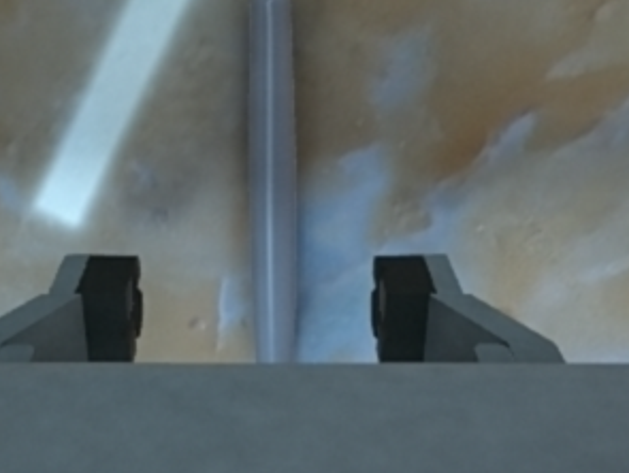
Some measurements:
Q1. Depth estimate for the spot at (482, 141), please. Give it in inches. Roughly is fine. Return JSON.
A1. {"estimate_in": 7}

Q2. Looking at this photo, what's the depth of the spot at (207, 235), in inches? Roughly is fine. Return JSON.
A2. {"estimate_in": 7}

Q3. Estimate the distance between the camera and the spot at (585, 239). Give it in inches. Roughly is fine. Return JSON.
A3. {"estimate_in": 8}

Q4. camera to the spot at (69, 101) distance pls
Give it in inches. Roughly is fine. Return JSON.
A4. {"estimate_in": 7}

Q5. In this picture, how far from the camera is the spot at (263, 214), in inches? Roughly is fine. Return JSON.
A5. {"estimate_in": 7}

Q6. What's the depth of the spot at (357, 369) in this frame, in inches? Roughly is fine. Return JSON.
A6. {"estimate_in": 5}

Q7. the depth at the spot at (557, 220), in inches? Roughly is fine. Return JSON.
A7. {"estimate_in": 8}

